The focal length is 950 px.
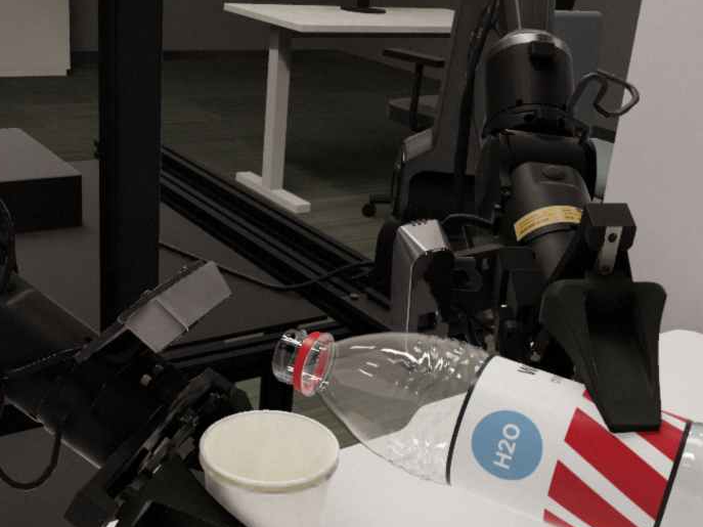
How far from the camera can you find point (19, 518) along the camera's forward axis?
103.7 cm

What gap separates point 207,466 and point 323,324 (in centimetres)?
53.5

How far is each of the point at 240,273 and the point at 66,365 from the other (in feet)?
1.987

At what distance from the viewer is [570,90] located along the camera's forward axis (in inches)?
23.51

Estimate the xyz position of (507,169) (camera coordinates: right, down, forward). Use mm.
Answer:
(91, -55, 553)

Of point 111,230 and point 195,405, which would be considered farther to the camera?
point 111,230

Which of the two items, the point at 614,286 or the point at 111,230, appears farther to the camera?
the point at 111,230

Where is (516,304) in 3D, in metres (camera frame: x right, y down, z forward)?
(0.081, 0.020, 0.466)

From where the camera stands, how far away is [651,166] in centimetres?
113.6

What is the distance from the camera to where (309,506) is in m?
0.477

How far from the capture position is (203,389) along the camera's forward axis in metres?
0.548

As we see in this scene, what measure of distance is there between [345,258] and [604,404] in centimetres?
74.2

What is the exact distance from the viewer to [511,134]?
0.572 metres

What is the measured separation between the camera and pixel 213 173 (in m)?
1.415

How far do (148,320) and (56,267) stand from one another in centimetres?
66.7

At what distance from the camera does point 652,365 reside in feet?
1.323
